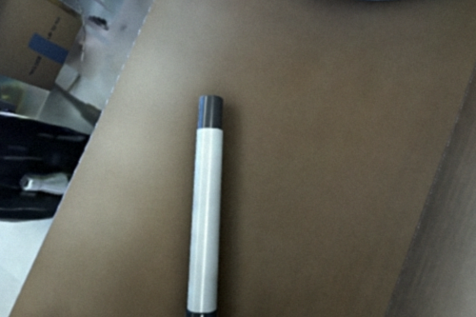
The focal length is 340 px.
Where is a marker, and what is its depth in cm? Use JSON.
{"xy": [198, 279], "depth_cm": 12.4}
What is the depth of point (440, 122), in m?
0.119
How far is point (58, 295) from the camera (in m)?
0.157
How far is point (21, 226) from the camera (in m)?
1.247
